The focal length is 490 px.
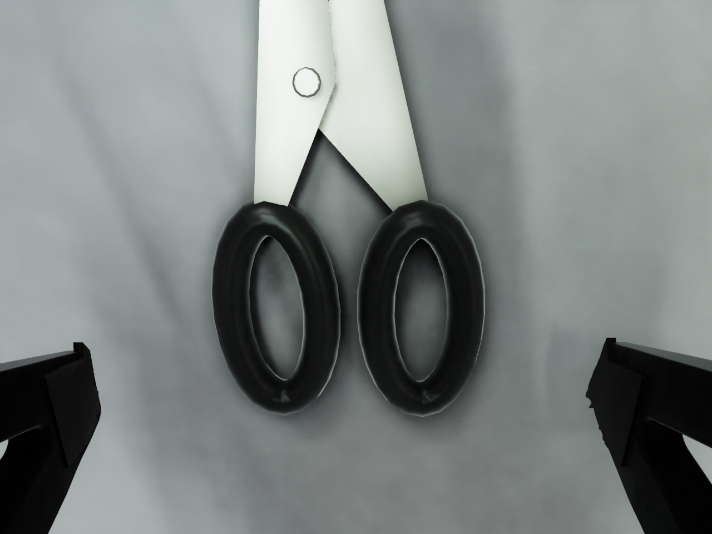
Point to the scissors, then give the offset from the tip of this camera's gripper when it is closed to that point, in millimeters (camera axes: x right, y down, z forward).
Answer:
(337, 74), offset (-2, -62, 12)

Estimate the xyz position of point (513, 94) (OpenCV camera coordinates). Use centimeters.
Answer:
(3.4, -3.8, 10.8)

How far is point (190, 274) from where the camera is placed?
0.400 ft

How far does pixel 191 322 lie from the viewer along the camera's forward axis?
12.7 cm

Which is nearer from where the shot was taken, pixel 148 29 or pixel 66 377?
pixel 66 377

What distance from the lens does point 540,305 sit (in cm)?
12.5

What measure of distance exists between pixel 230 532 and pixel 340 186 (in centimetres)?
11.3

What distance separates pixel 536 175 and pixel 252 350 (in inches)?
3.12

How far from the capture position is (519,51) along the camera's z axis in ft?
0.34

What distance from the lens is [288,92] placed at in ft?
0.33

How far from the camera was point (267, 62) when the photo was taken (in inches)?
3.93

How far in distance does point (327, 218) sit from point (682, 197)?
0.08 m

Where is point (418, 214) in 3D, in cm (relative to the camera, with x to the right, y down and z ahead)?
(1.4, -1.1, 10.8)

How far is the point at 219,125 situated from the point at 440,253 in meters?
0.06

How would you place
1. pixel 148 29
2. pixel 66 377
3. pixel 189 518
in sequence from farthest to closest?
pixel 189 518
pixel 148 29
pixel 66 377

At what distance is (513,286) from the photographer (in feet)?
0.41

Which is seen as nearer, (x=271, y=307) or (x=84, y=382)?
(x=84, y=382)

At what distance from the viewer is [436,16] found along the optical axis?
0.335 feet
